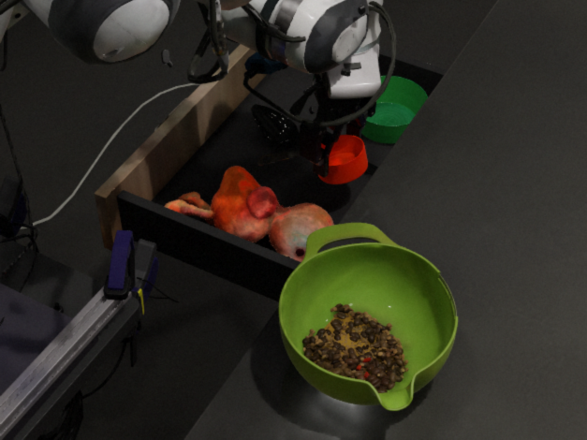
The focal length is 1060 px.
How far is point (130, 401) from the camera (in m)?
2.181
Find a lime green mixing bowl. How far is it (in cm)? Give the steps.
Position in the image: (361, 285)
Edge pixels: (291, 273), (440, 368)
Size in pixels = sqrt((440 - 291)**2 + (368 - 273)**2) = 177 px
Actual size ~ 19.3 cm
Depth = focal length * actual size / size in pixels = 1060 * 19.3 / 177 = 115.6 cm
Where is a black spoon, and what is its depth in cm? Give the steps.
Position in the image: (286, 133)
Edge pixels: (252, 111), (295, 140)
Size in pixels = sqrt((295 - 252)**2 + (140 - 111)**2) = 52 px
Actual size ~ 7.9 cm
Depth = focal length * actual size / size in pixels = 1060 * 7.9 / 52 = 161.0 cm
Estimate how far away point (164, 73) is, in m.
2.957
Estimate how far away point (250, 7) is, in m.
1.174
